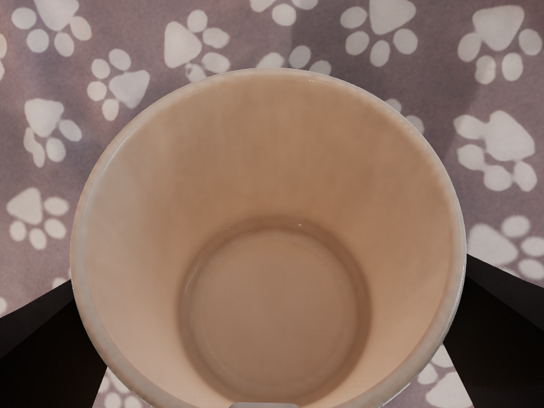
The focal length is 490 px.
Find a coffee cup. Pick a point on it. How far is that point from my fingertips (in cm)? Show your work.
Where the fingertips would meet: pixel (270, 259), depth ≈ 13.8 cm
Coffee cup: pixel (224, 249), depth ≈ 17.4 cm
Ahead = object depth − fingertip depth = 17.4 − 13.8 = 3.6 cm
Right of the fingertips ≈ -1.5 cm
Down from the fingertips ≈ 0.4 cm
Total distance = √(ahead² + right² + down²) = √(3.6² + (-1.5)² + 0.4²) = 3.9 cm
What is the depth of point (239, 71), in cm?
12.1
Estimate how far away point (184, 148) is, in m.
0.13
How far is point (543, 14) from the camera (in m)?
0.20
